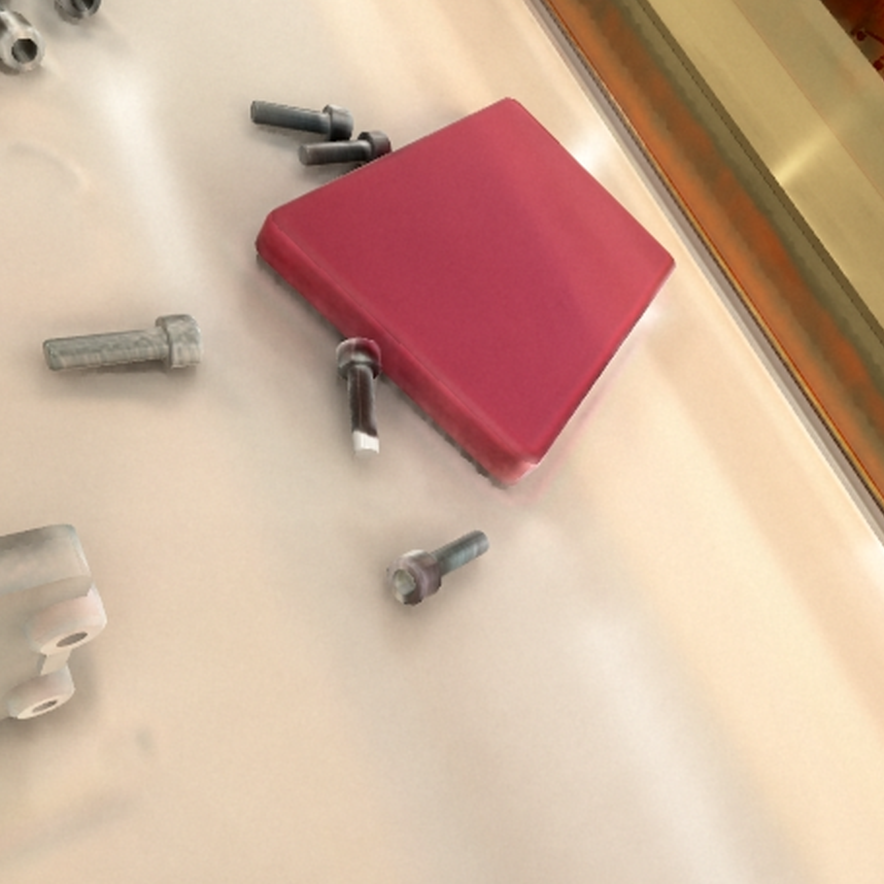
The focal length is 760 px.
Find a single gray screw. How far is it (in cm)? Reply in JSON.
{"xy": [150, 342], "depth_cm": 14.0}
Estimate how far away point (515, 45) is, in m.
0.31
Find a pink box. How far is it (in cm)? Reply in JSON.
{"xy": [546, 306], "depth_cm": 20.7}
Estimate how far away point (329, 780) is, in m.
0.12
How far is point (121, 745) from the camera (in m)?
0.11
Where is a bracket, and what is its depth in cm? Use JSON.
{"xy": [14, 636], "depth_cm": 8.1}
